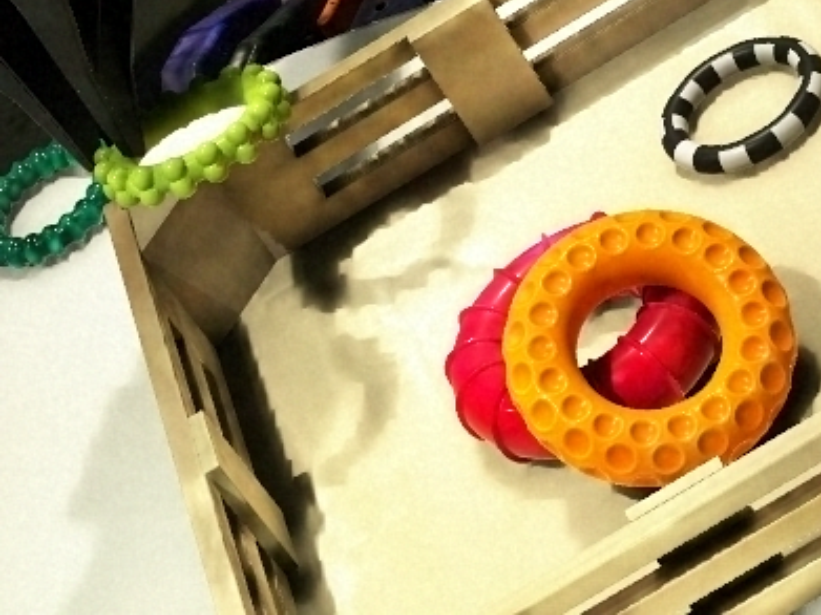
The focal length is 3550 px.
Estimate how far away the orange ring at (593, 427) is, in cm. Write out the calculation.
Physical size ≈ 8.9 cm
Opposite edges: (510, 396), (787, 297)
Apparent size = sqrt((787 - 510)^2 + (396 - 297)^2) = 294 px
Distance = focal length * physical size / apparent size = 3550 * 8.9 / 294 = 107.5 cm
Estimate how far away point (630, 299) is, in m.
1.15
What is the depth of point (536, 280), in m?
1.08
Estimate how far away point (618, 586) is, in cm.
105.7
